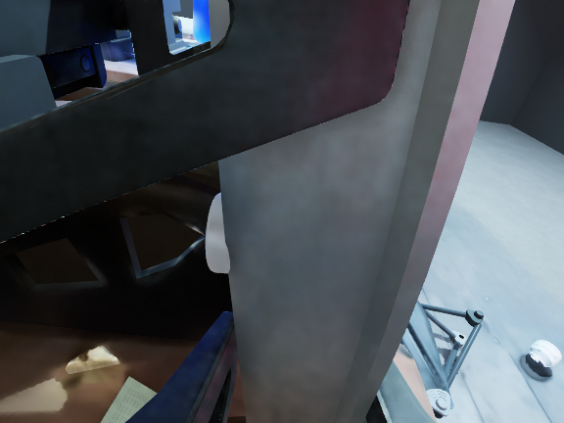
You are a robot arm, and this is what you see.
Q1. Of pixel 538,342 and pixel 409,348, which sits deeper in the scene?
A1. Pixel 538,342

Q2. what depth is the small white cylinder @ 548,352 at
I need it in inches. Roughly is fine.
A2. 37 in

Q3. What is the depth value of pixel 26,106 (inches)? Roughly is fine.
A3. 3 in

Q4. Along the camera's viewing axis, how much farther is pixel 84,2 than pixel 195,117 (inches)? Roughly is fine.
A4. 3 in

